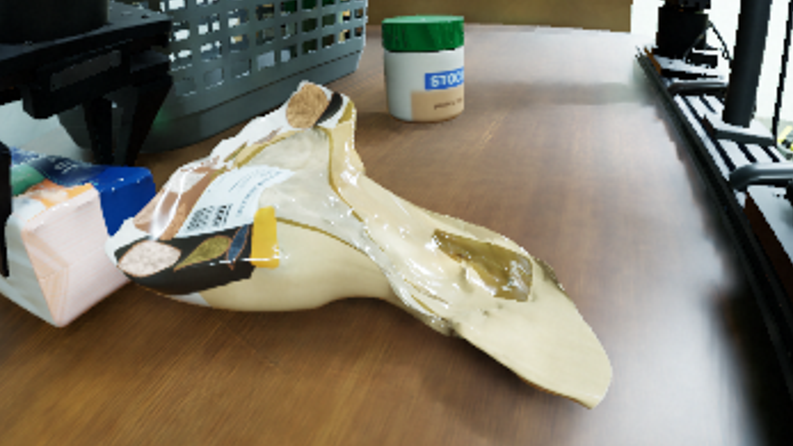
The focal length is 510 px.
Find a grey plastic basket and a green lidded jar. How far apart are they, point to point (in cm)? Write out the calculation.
Grey plastic basket: at (238, 92), depth ≈ 40.0 cm
Green lidded jar: at (435, 94), depth ≈ 38.8 cm
Gap in the image plane ≈ 17.3 cm
Depth gap = 40.0 − 38.8 = 1.2 cm
Total distance = √(gap in the image plane² + depth gap²) = √(17.3² + 1.2²) = 17.3 cm
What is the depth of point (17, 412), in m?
0.14
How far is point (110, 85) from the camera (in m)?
0.17
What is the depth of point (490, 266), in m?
0.20
